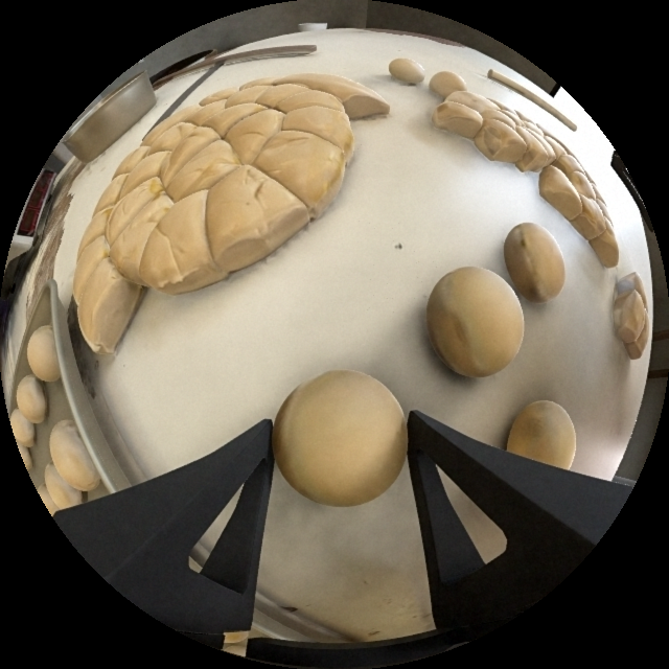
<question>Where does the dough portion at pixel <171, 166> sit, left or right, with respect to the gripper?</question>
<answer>left</answer>
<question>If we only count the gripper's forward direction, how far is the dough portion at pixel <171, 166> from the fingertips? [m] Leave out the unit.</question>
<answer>0.074</answer>
